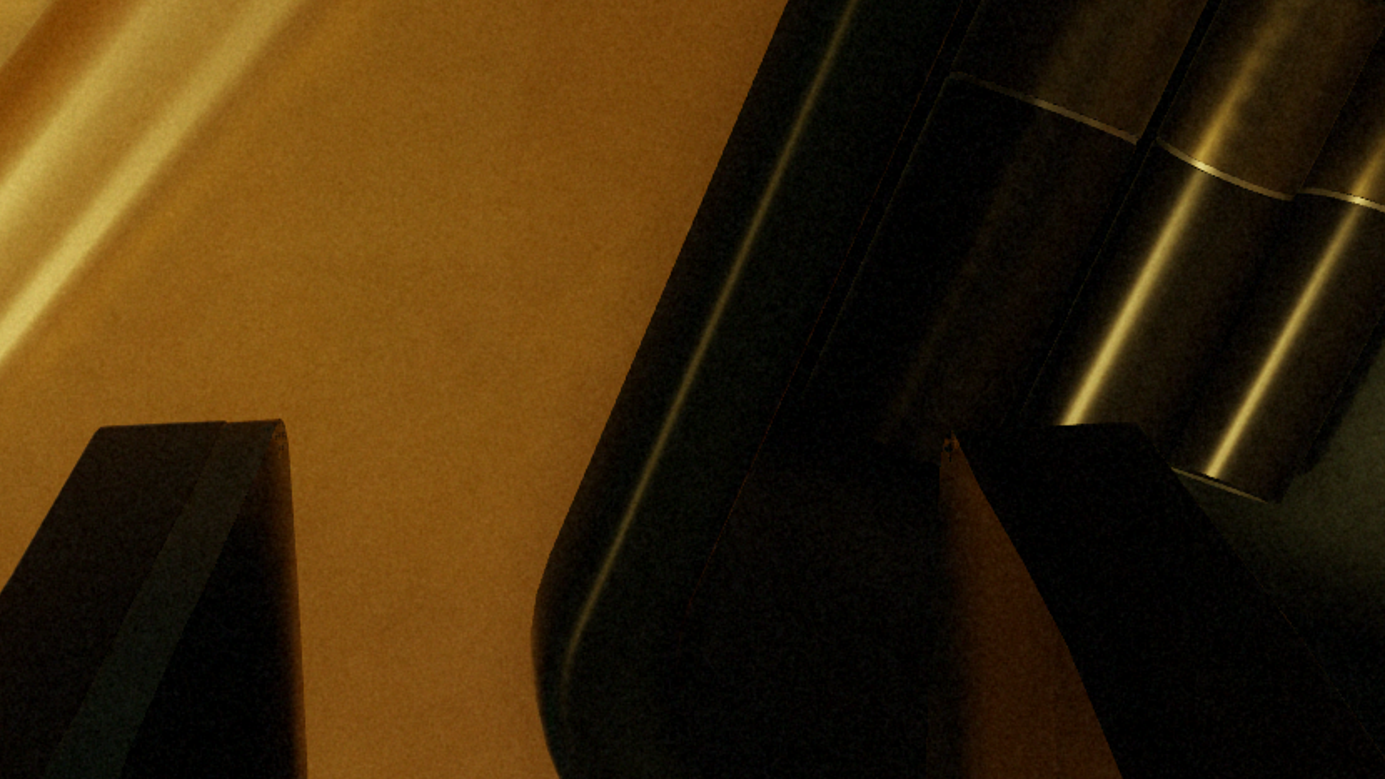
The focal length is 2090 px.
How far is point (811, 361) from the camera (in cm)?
17.4
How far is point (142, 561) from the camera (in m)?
0.062
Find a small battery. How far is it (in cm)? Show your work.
Position in the image: (1275, 35)
Edge pixels: (1138, 171), (1274, 240)
Size in the image = √((1274 − 1138)² + (240 − 171)²) = 153 px
Physical size ≈ 1.2 cm
Depth = focal length × physical size / size in the image = 2090 × 1.2 / 153 = 16.4 cm
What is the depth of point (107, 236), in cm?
17.2
